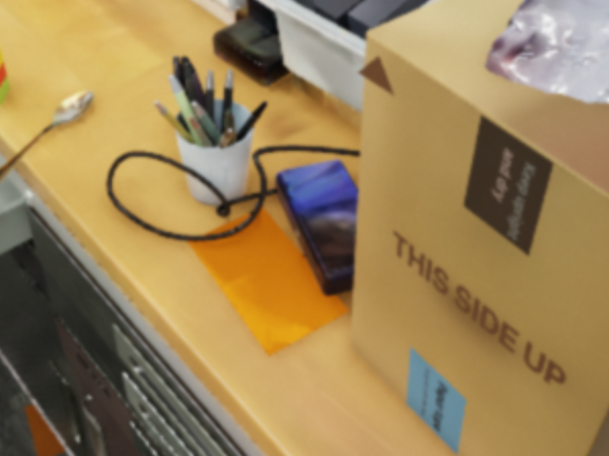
distant one of point <473, 29>, the orange paper seen at <265, 292>: orange paper seen at <265, 292>
distant one of point <453, 389>, the pen cup seen at <225, 176>: pen cup seen at <225, 176>
distance from camera to point <343, 383> (millimeters): 724
distance from point <367, 190> to the pen cup seen at <225, 176> (millimeters): 247
lens-to-point <367, 190> distance (millimeters): 610
point <559, 446> camera distance (millimeters): 567
